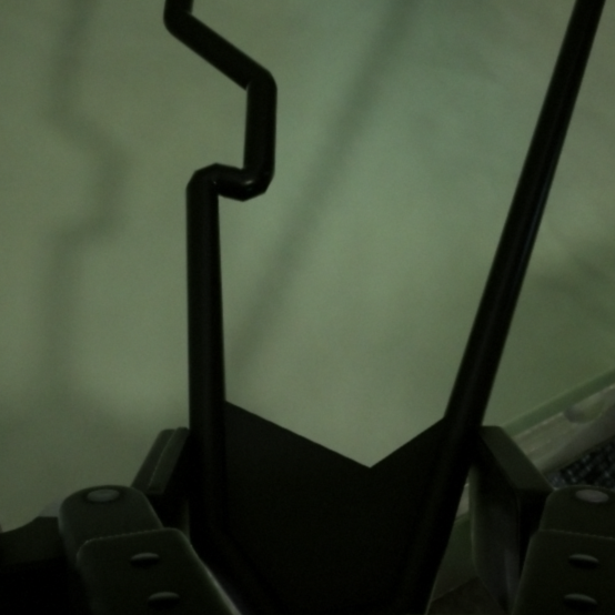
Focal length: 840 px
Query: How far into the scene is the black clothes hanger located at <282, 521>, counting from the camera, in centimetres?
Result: about 14.6 centimetres
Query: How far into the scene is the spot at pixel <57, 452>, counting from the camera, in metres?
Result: about 0.239 metres
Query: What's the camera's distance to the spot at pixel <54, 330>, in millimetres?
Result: about 258 millimetres
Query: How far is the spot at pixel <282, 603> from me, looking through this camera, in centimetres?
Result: about 13.8 centimetres
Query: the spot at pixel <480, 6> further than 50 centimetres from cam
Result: no
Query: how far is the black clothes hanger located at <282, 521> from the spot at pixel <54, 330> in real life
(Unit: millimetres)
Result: about 138 millimetres
